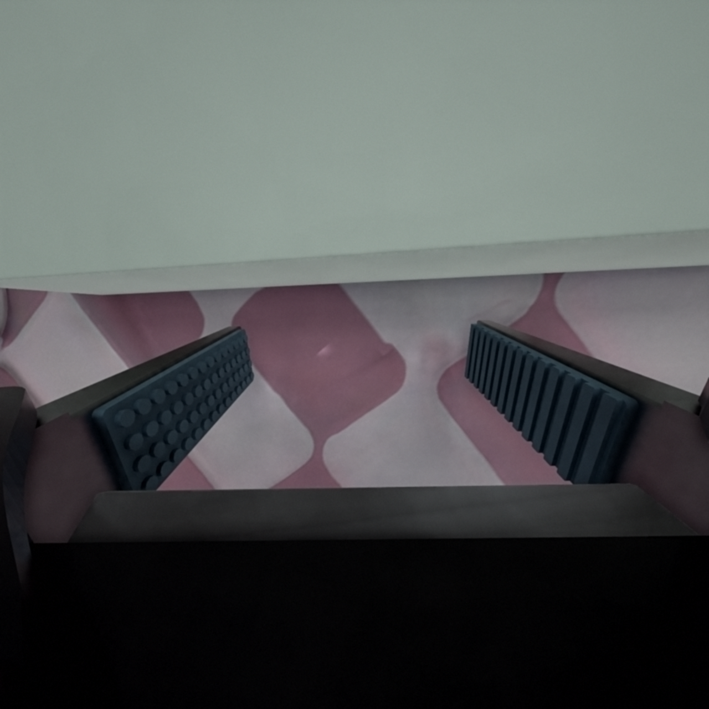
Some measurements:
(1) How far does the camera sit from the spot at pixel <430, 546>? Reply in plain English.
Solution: Maybe 0.020 metres.
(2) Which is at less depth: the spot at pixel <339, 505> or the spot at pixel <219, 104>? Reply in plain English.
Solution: The spot at pixel <339, 505> is nearer.
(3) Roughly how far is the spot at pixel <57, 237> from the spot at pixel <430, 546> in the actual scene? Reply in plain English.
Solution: About 0.136 metres apart.
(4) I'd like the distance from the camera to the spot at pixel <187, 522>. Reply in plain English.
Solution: That's 0.024 metres.
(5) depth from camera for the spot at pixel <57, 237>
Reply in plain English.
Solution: 0.086 metres.
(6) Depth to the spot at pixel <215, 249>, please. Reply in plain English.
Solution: About 0.077 metres from the camera.
